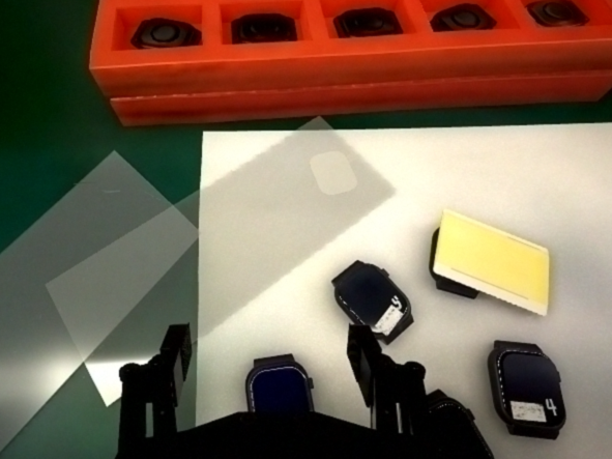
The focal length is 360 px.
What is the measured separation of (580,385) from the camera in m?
0.274

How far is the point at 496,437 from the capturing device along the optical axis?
0.252 m

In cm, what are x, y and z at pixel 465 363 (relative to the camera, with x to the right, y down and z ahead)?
(10.3, 9.1, 26.8)

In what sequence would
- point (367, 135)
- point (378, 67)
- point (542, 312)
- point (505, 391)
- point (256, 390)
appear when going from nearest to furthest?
point (256, 390) → point (505, 391) → point (542, 312) → point (378, 67) → point (367, 135)

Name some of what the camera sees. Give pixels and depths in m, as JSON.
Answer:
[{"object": "red tray", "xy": [577, 87], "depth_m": 0.369}, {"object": "clear plastic sheet", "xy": [234, 234], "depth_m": 0.277}, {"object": "black smartwatch", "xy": [521, 368], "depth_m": 0.259}, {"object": "pale yellow card", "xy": [505, 277], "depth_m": 0.280}]

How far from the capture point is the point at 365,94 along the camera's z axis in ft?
1.074

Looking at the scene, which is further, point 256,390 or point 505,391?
point 505,391

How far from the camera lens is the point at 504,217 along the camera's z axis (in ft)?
1.054

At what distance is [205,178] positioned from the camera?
29.6cm

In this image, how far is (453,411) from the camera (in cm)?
24.1

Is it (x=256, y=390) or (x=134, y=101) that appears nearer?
(x=256, y=390)

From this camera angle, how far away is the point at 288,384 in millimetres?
230

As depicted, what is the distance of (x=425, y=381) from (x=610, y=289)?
16.3cm

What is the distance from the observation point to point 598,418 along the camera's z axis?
267 millimetres

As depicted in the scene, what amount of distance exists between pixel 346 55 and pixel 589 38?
0.654 feet

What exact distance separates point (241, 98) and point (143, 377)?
0.800 feet

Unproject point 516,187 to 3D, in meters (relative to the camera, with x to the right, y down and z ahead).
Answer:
(0.171, -0.037, 0.335)

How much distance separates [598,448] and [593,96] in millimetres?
304
